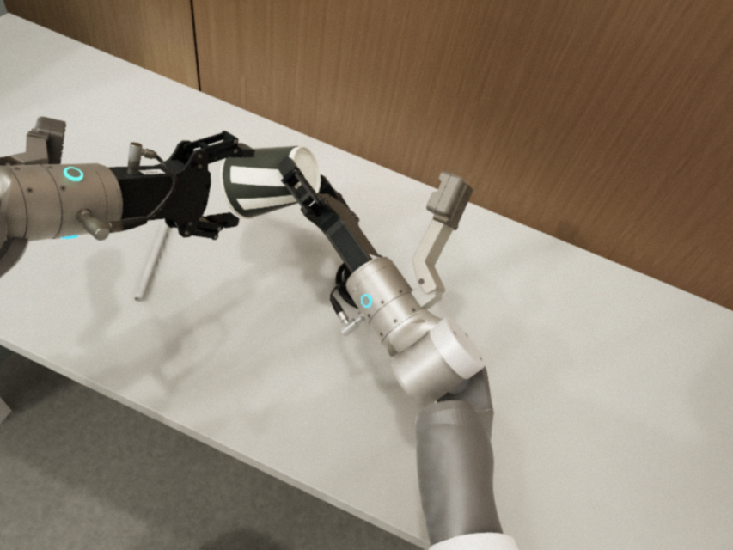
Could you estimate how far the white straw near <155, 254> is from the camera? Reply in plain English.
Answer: Roughly 716 mm.
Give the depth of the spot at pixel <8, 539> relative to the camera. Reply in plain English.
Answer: The depth is 1151 mm.
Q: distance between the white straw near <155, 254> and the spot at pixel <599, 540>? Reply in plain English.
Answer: 617 mm
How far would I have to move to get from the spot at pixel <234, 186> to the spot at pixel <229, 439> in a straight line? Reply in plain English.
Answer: I'd say 279 mm.
